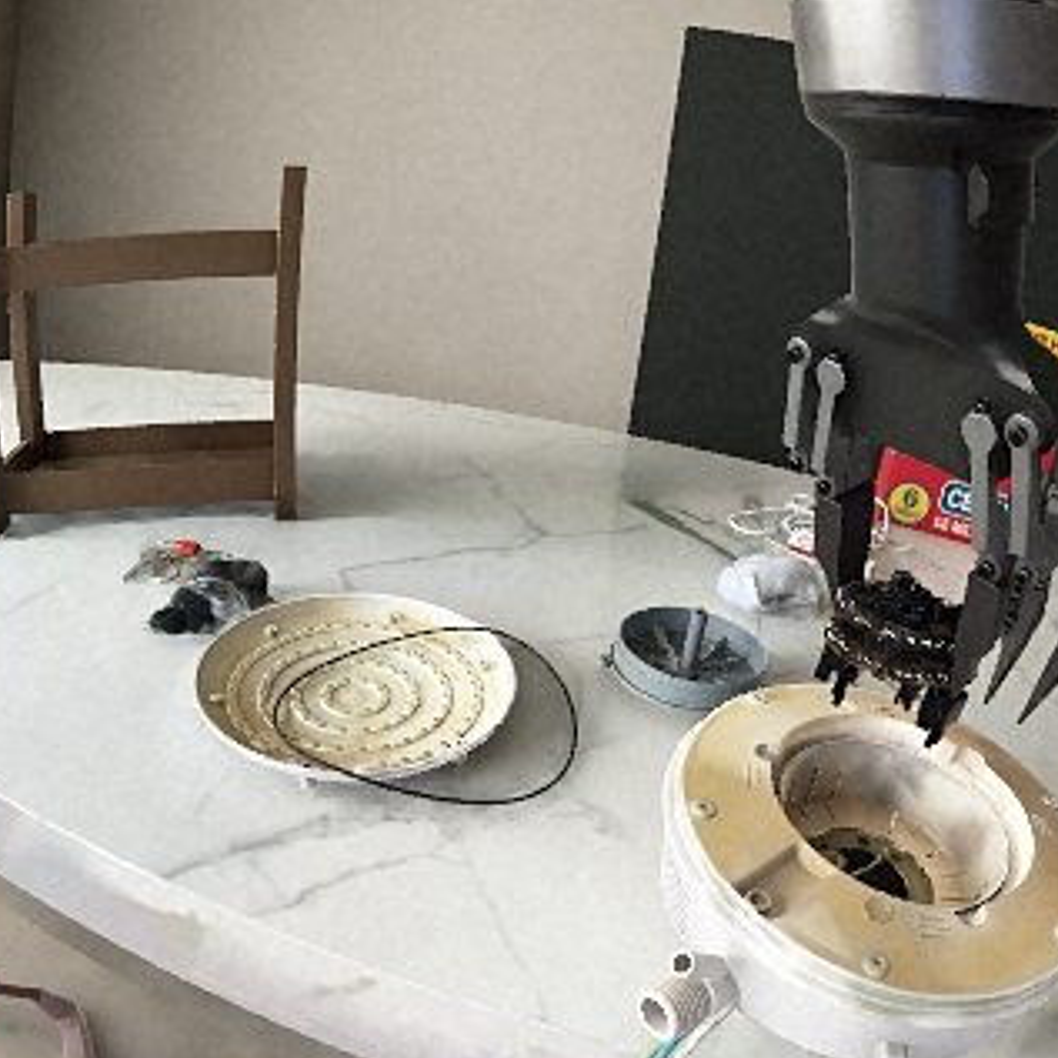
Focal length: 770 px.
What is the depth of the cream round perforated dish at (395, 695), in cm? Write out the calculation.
Real span ≈ 19.6 cm
Edges: (197, 701), (517, 672)
Span in the image = √((517 − 197)² + (701 − 672)²) = 321 px
Depth = focal length × real span ÷ span in the image = 770 × 19.6 ÷ 321 = 47.0 cm
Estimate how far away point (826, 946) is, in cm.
21.8
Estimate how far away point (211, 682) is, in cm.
44.1
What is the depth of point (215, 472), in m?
0.67
